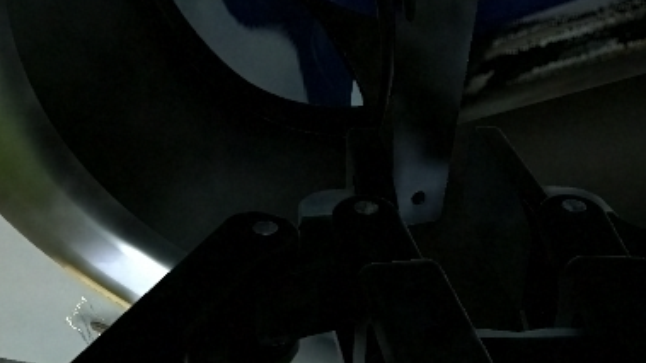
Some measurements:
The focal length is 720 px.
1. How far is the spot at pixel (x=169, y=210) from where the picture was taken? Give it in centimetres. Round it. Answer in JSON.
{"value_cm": 16}
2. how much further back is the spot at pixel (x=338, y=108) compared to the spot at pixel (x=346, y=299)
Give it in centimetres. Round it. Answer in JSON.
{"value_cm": 7}
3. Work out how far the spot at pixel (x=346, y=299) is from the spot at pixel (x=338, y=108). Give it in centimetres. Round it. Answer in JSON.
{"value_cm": 9}
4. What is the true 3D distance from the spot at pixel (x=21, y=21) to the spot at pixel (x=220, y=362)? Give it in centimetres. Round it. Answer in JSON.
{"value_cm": 6}
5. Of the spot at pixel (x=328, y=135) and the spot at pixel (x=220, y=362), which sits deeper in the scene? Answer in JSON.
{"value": "spot at pixel (x=328, y=135)"}
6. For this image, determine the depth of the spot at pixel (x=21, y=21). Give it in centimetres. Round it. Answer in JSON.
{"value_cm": 11}
